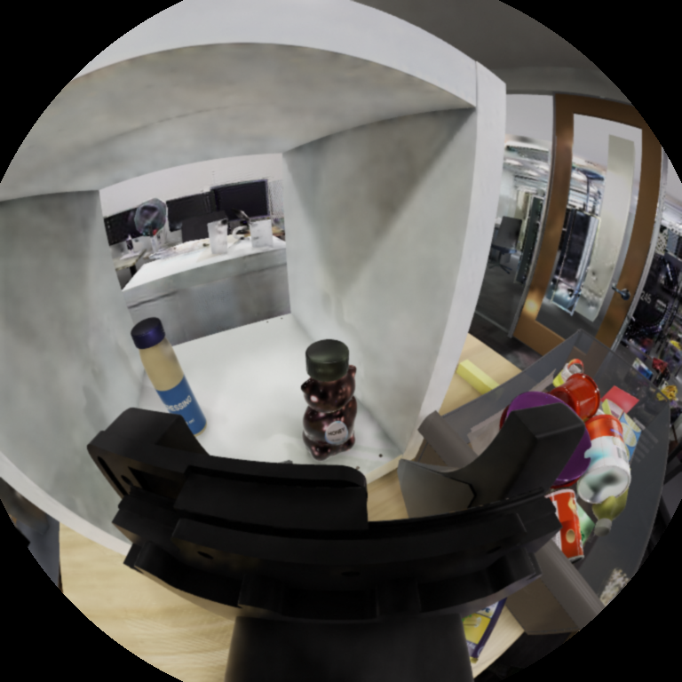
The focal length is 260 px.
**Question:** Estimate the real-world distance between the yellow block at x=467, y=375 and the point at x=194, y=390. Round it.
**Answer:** Roughly 48 cm.

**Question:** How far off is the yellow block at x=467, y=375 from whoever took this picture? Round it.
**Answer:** Close to 44 cm.

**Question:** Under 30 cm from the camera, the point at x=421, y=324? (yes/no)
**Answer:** Yes.

